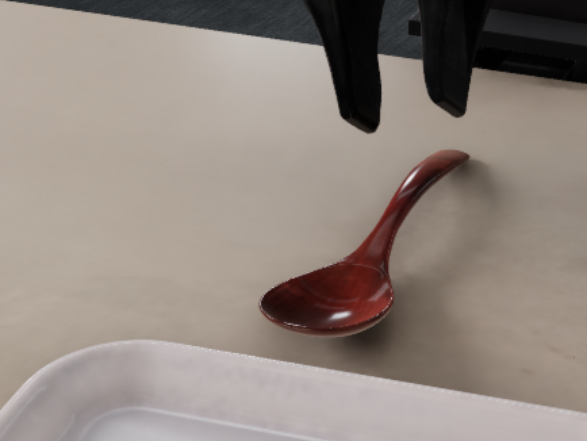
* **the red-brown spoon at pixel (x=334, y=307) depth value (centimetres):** 41.1
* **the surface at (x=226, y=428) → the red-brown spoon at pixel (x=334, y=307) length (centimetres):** 7.0
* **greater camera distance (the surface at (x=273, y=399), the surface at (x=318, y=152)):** surface at (x=318, y=152)
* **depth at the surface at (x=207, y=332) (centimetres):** 41.0
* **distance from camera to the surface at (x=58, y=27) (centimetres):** 69.2
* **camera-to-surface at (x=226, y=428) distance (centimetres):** 35.9
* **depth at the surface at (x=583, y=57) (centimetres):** 58.1
